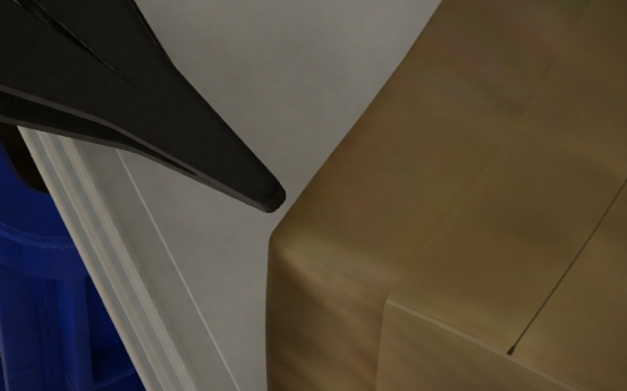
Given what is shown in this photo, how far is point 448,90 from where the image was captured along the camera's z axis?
49.8cm

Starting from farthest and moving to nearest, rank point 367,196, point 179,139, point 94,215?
point 94,215 → point 179,139 → point 367,196

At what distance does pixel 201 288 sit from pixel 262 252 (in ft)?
0.051

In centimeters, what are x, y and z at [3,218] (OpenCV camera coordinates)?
(-8.6, 0.6, 80.1)

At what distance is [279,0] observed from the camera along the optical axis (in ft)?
2.102

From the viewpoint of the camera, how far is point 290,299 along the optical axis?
1.614ft

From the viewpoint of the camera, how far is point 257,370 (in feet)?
1.939

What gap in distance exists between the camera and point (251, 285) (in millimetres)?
602

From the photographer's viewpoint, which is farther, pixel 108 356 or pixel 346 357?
pixel 108 356

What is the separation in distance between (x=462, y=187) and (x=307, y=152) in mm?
135

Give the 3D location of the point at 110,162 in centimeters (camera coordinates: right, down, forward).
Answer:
(-4.3, -0.7, 61.7)

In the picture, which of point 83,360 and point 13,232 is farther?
point 83,360

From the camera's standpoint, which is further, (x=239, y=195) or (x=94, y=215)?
(x=94, y=215)

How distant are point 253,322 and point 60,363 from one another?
11.39 inches

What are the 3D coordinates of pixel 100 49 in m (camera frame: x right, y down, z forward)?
(-0.038, -0.026, 0.514)

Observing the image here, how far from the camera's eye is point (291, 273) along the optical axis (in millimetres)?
484

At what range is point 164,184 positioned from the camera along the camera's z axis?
2.015ft

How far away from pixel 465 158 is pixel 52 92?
0.251 feet

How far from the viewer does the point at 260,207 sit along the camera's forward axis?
53.0 centimetres

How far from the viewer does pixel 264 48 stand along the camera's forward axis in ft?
2.079

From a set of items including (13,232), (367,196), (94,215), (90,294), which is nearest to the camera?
(367,196)

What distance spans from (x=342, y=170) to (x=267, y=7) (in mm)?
157

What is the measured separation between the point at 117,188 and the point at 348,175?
0.135 meters
